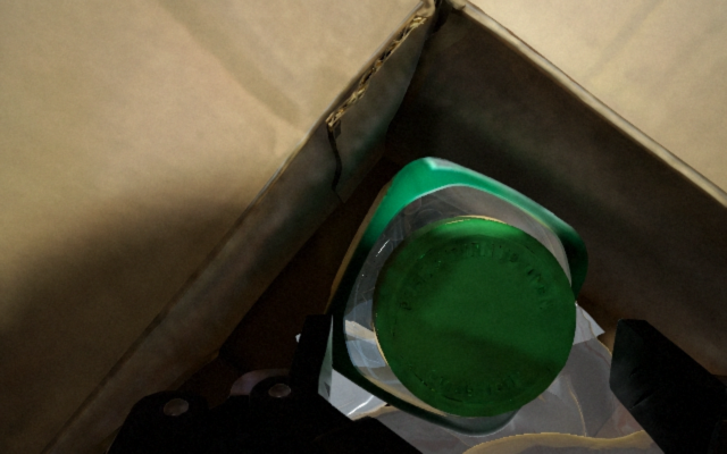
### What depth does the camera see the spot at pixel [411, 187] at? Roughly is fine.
20 centimeters

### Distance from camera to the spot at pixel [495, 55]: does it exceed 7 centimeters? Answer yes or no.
yes

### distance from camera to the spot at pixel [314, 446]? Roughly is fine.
9 centimeters

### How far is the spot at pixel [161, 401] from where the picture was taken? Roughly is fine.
11 centimeters

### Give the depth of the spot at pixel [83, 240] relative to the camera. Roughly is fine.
11 centimeters

